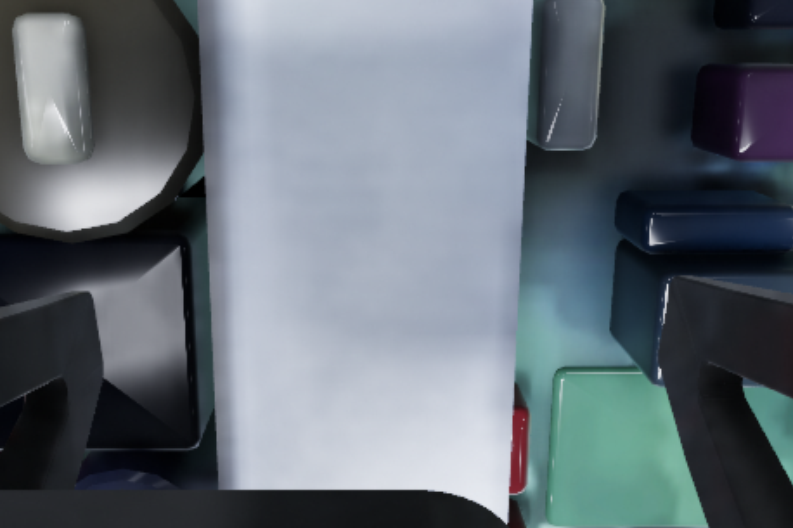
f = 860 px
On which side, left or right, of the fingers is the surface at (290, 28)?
Left, as far as I can tell.
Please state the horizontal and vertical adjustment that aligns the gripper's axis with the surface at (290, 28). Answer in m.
Shift 0.015 m to the left and 0.035 m up.
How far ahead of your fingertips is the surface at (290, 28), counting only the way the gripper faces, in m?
It's 0.039 m.
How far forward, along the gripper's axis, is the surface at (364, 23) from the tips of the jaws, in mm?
That'd be 39 mm.
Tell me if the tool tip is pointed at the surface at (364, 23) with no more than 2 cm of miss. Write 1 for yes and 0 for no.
0
